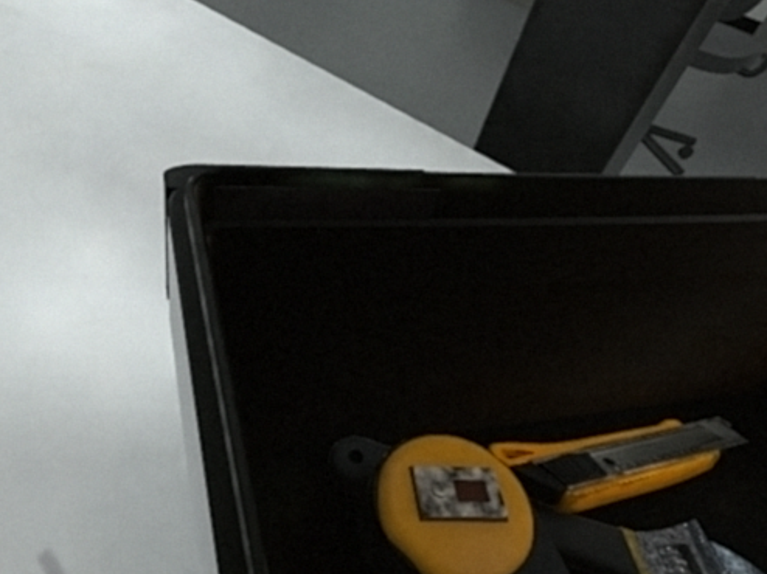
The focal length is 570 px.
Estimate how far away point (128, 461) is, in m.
0.25
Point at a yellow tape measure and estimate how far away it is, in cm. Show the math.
Location: (419, 515)
Opposite edges: (357, 522), (546, 530)
Size in the image = sqrt((546 - 357)^2 + (530 - 522)^2) = 189 px
Physical size ≈ 6.9 cm
Depth = focal length * physical size / size in the image = 570 * 6.9 / 189 = 20.8 cm
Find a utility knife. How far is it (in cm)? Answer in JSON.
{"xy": [623, 470], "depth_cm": 25.9}
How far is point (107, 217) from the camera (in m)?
0.36
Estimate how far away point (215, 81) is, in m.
0.52
